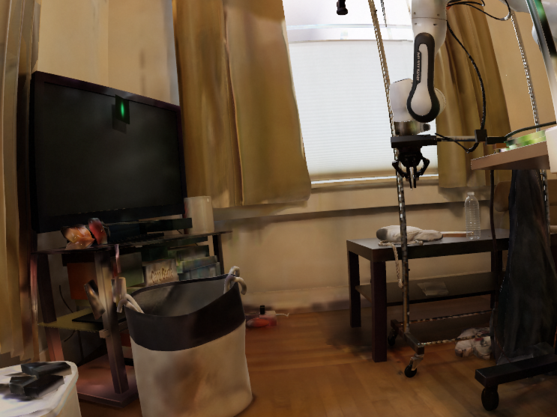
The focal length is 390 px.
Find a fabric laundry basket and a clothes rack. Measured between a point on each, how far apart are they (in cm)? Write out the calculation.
Fabric laundry basket: at (170, 332), depth: about 101.8 cm
Clothes rack: at (419, 355), depth: about 124.5 cm
Difference across the image: about 82.7 cm
Depth difference = 124.5 - 101.8 = 22.7 cm
Total distance = sqrt(difference across the image^2 + depth difference^2) = sqrt(82.7^2 + 22.7^2) = 85.8 cm
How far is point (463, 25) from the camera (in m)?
1.971
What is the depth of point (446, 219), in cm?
227.1
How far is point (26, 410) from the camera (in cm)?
74.7
